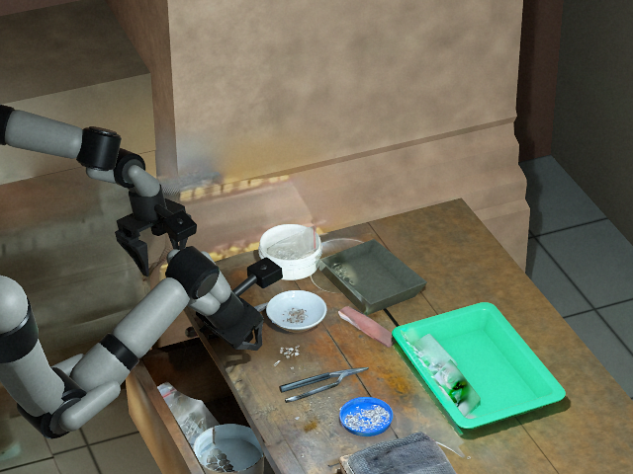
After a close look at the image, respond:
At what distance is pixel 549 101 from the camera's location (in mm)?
4906

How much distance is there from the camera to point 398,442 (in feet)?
9.276

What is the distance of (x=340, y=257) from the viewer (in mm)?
3249

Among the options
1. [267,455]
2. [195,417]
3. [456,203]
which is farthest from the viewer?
[456,203]

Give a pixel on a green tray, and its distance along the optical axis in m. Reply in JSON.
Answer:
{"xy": [472, 347], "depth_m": 3.065}

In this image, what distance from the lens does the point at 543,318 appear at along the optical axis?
312.8 centimetres

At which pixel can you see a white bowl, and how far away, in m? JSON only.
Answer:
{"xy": [298, 302], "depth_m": 3.144}

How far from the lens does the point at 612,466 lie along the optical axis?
2842mm

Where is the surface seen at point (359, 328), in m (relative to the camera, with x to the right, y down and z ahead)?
(0.071, 0.152, 3.103)

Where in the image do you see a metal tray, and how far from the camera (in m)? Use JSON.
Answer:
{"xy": [359, 279], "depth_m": 3.210}

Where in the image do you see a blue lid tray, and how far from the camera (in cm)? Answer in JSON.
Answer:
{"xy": [349, 408], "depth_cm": 294.7}

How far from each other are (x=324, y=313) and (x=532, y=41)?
1865mm

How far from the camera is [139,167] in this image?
304.1cm

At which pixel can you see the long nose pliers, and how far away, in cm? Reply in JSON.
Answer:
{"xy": [311, 380], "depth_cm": 298.9}

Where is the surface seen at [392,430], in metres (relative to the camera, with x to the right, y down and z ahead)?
(0.118, 0.301, 2.910)

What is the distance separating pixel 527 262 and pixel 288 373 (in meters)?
1.720

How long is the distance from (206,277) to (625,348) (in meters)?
1.832

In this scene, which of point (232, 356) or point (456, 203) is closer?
point (232, 356)

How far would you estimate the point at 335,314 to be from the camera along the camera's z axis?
3.139 metres

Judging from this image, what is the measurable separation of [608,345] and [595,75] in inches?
28.17

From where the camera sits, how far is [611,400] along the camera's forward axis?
2963 millimetres

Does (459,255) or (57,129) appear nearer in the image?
(57,129)

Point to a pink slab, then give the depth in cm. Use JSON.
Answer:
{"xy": [387, 339], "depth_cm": 307.6}
